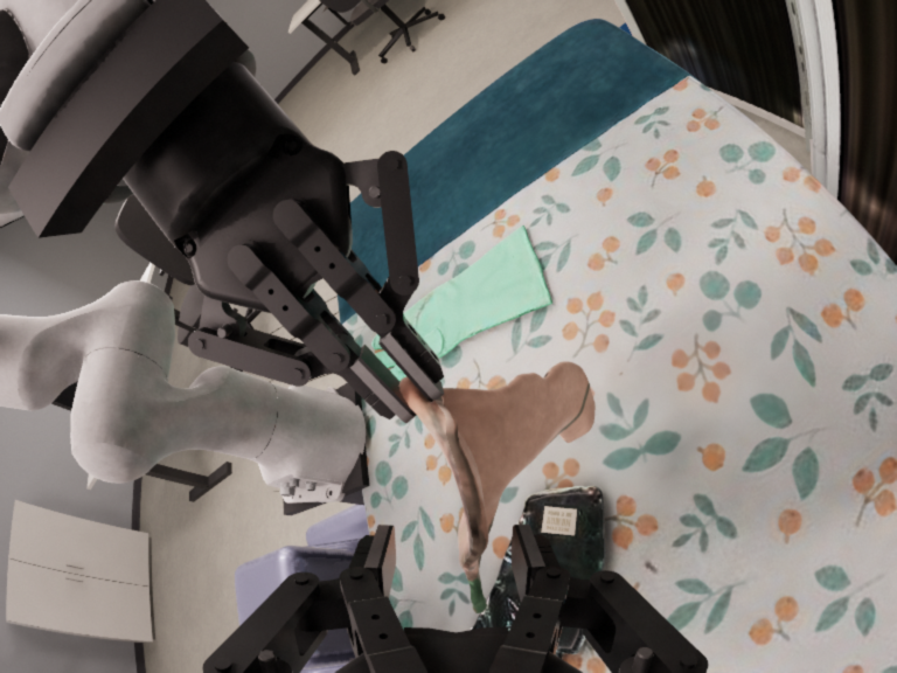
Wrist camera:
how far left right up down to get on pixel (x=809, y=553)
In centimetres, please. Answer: 29.8 cm to the right, then 9.6 cm down
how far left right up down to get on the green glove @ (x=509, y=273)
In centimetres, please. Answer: 7.6 cm to the right, then 13.7 cm up
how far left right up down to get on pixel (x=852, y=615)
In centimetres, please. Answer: 32.7 cm to the right, then 13.8 cm down
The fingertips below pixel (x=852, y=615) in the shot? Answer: no
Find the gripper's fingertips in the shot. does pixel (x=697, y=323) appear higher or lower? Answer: higher
